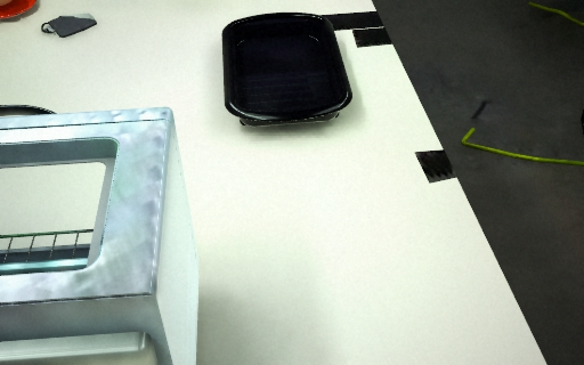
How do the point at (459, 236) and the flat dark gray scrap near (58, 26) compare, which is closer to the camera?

point at (459, 236)

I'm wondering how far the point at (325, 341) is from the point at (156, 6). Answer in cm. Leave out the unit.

67.2

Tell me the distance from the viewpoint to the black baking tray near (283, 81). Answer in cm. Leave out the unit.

88.9

